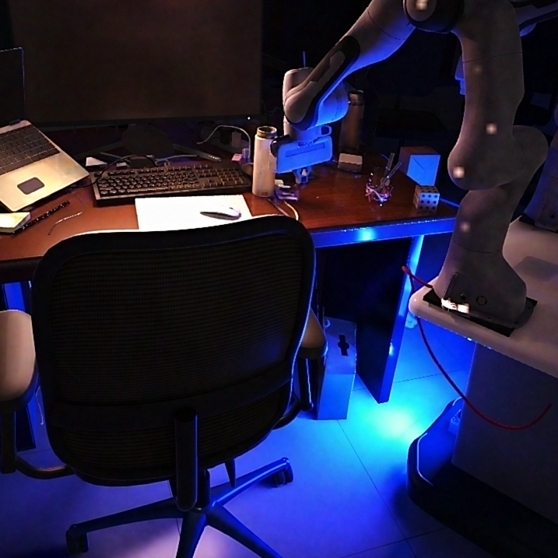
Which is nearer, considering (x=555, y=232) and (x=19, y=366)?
(x=19, y=366)

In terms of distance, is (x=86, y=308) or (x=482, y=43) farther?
(x=482, y=43)

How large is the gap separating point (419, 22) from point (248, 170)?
2.554 ft

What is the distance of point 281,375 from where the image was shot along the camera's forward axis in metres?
1.22

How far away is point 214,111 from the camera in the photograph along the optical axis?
1.95 metres

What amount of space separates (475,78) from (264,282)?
59.2 cm

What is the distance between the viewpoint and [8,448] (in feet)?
4.10

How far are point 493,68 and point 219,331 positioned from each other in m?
0.71

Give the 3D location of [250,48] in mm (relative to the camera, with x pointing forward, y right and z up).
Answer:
(1898, -88, 721)

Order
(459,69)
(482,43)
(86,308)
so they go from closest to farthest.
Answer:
(86,308) < (482,43) < (459,69)

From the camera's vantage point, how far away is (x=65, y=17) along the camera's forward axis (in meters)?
1.70

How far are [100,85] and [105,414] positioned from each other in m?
1.11

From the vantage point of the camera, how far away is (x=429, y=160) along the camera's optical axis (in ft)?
7.03

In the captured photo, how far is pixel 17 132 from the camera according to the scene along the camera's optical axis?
1.73 meters

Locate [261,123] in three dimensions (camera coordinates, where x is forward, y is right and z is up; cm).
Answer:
(230.9, -6.5, 59.2)

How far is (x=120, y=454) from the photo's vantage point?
117.8 cm

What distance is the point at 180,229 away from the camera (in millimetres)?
849
